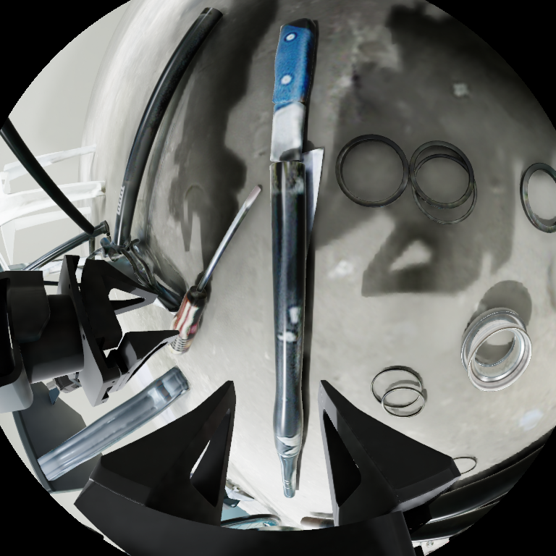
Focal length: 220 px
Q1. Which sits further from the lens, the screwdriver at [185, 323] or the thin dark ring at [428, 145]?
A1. screwdriver

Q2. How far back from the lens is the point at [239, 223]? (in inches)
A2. 6.5

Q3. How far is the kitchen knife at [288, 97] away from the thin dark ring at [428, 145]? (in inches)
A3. 3.4

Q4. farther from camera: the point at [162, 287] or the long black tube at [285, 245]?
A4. point at [162, 287]

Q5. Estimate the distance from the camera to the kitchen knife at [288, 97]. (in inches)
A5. 4.0

